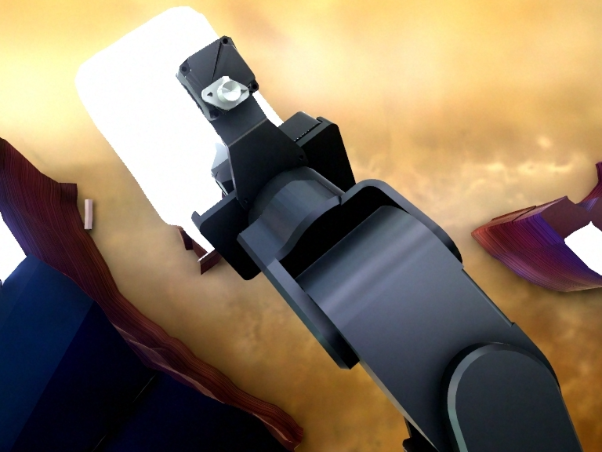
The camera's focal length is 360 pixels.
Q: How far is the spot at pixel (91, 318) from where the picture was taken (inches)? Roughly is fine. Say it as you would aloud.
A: thirteen inches
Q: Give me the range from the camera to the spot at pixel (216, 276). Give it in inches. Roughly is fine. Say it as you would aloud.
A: seventeen inches
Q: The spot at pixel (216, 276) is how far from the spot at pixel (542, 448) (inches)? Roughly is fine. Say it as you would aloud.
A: fourteen inches
